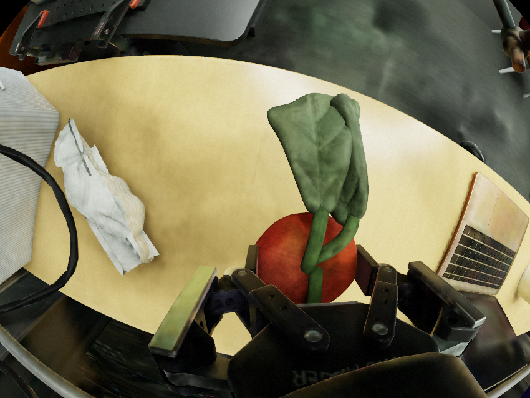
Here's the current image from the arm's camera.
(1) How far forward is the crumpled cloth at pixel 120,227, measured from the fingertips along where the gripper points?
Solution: 2.1 inches
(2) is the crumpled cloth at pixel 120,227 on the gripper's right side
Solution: no
